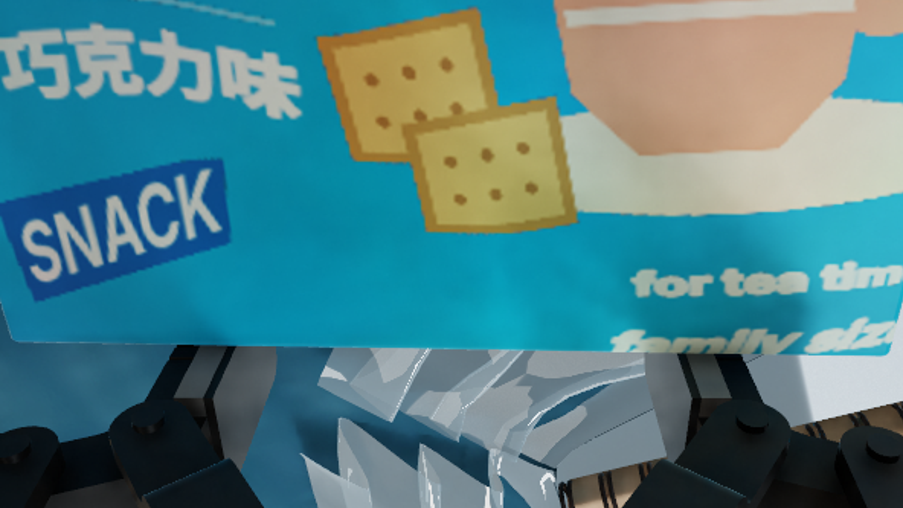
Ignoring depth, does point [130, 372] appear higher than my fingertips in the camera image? No.
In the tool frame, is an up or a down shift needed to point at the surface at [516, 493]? It's down in the gripper's frame.
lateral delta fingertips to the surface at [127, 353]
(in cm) Something like 8.7 cm left.
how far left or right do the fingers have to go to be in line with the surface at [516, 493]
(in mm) Probably 14 mm right.
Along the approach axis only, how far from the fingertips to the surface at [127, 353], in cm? Something like 2.4 cm.
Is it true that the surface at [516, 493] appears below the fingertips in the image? Yes.
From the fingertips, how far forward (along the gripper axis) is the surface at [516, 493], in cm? Approx. 2.2 cm.
